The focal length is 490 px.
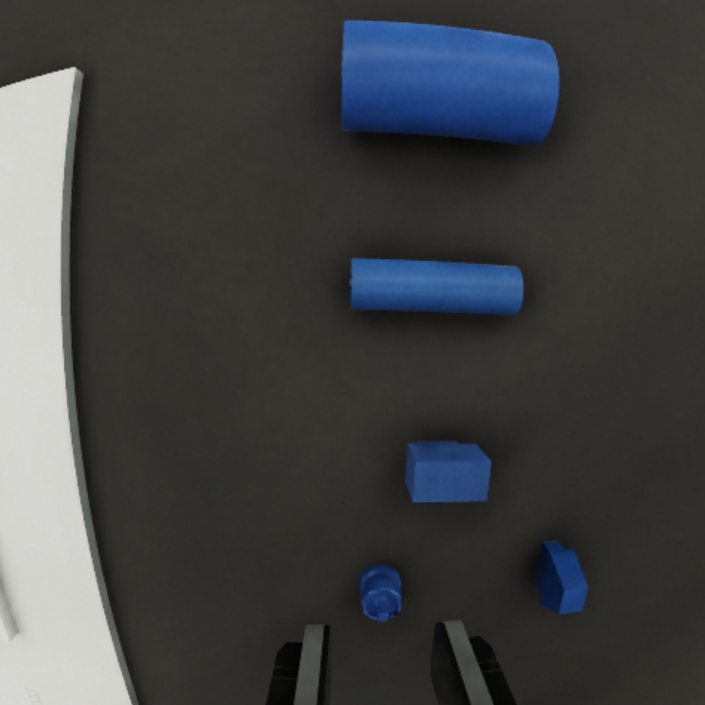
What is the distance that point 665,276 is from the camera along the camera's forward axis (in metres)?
0.149

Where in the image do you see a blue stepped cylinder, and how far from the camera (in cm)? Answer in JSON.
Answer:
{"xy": [386, 592], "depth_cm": 14.6}

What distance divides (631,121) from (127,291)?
0.601 feet

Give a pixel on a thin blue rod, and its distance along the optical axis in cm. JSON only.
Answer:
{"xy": [465, 291], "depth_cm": 13.4}

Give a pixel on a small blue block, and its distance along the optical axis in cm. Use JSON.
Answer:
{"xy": [556, 567], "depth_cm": 14.2}

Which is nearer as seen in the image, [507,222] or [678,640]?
[507,222]

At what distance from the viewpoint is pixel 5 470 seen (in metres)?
0.147

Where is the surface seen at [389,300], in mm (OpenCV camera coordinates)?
(10, -14, 135)

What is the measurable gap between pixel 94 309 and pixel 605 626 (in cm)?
23.3

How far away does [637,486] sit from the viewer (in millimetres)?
157

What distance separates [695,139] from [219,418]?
201mm

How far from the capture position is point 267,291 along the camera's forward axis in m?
0.148

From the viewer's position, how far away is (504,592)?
16.1 cm

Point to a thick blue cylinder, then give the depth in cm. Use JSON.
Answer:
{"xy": [427, 70], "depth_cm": 11.0}

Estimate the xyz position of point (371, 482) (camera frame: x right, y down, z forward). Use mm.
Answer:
(6, 42, 155)

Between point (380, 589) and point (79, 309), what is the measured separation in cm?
13.6

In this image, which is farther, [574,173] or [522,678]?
[522,678]

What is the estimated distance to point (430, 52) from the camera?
4.27 inches

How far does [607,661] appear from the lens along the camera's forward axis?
0.167 meters

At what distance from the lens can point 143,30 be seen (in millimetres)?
137
